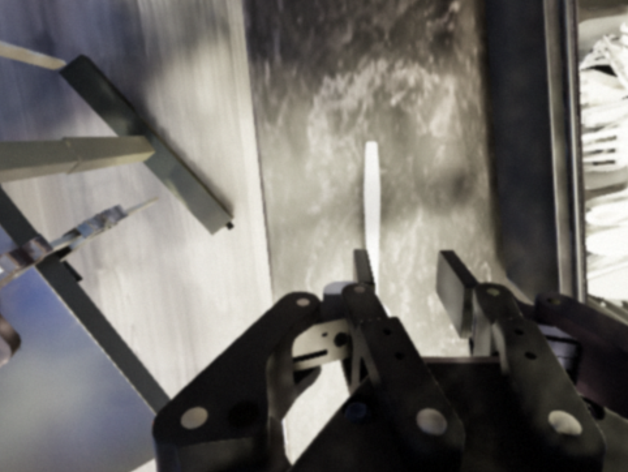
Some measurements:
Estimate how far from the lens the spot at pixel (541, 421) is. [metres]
roughly 0.068m
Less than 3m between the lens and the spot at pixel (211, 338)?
yes
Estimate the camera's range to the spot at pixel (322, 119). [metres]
roughly 0.215m
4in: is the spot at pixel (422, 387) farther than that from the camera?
no
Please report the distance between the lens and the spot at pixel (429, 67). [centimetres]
roughly 20.7cm
